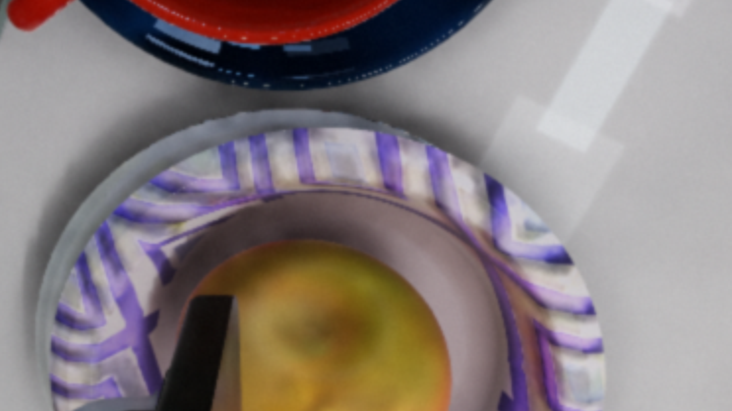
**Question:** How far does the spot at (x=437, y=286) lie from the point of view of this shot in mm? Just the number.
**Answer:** 305

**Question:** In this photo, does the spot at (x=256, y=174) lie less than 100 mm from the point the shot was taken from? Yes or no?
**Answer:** No.

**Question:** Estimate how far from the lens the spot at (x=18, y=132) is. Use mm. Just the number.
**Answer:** 288

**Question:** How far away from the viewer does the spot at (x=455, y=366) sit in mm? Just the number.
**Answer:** 315

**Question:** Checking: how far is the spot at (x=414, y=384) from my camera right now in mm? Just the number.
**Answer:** 249

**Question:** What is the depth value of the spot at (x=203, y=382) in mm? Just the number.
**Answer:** 127

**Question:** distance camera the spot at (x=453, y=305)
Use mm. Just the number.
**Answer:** 308

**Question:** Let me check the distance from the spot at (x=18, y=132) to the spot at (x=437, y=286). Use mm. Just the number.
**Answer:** 128

